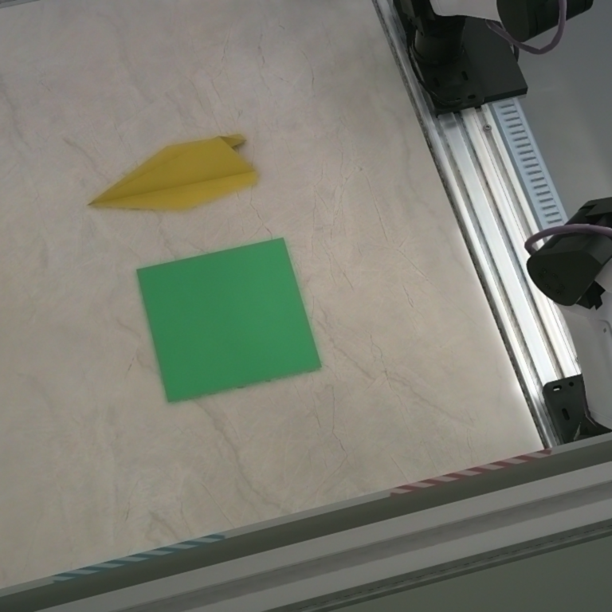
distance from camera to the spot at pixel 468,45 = 6.7 feet
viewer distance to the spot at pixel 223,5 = 6.9 feet
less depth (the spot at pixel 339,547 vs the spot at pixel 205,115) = The spot at pixel 339,547
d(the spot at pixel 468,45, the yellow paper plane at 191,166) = 1.4 feet
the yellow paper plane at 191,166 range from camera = 6.3 feet
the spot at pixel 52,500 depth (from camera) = 5.7 feet
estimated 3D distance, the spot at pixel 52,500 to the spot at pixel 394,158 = 2.1 feet
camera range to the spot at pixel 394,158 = 6.5 feet
